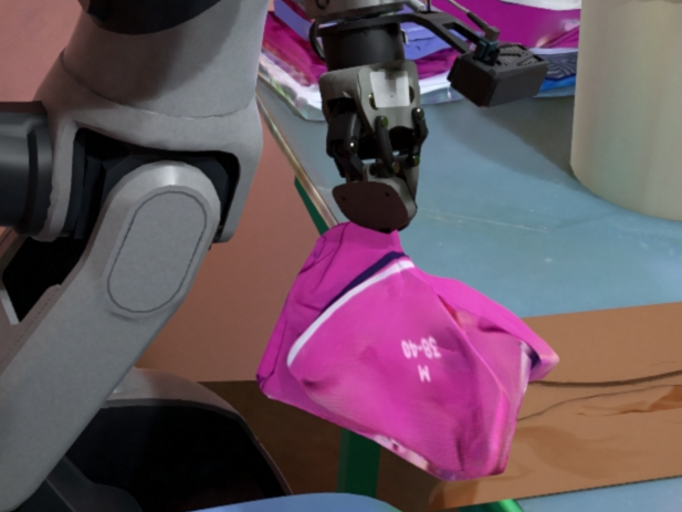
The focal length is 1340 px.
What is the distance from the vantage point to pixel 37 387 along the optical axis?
155.0 cm

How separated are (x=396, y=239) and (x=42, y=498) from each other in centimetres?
87.8

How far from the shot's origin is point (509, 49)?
914mm

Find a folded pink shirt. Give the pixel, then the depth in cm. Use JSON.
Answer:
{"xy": [347, 344], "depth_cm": 95.7}

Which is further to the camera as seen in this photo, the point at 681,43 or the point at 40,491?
the point at 40,491

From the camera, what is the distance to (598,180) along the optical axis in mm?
1536

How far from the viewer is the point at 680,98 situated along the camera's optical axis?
142.1 centimetres

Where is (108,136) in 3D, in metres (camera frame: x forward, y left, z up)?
(1.520, 0.263, 0.135)

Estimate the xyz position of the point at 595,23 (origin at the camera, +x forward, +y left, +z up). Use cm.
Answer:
(146.4, -27.8, 25.4)

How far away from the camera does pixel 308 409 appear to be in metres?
0.97

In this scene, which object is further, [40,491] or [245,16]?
[40,491]

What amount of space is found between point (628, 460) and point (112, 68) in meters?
0.69

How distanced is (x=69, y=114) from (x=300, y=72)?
1.144ft

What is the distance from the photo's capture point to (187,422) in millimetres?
1984

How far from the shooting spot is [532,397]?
1.19 meters

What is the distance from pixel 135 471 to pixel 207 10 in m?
0.84

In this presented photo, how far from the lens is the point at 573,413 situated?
46.21 inches

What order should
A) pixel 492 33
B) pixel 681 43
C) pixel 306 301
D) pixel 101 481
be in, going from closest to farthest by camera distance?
1. pixel 492 33
2. pixel 306 301
3. pixel 681 43
4. pixel 101 481
